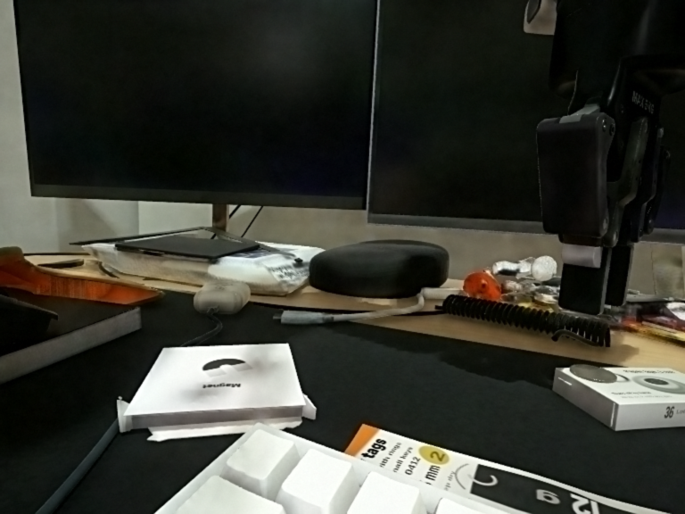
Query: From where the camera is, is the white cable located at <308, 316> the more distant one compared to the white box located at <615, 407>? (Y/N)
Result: Y
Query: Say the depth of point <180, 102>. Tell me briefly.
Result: Somewhere near 0.603 metres.
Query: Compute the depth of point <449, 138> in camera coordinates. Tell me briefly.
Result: 0.536 metres, roughly.
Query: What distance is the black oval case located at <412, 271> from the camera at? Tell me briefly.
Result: Around 0.512 metres.
